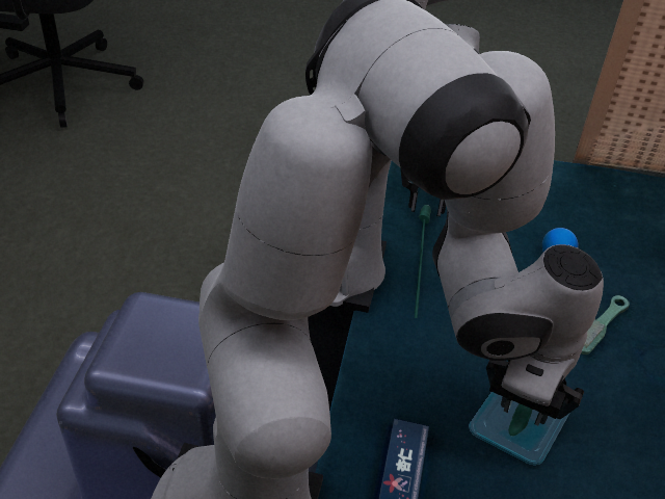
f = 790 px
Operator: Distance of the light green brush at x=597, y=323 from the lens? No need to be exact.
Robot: About 4 ft
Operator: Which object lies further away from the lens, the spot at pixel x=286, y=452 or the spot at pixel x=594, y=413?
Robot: The spot at pixel x=594, y=413
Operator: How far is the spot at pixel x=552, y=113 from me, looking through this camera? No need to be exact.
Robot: About 2 ft
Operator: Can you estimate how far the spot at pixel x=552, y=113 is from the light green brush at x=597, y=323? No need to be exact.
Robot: About 2 ft
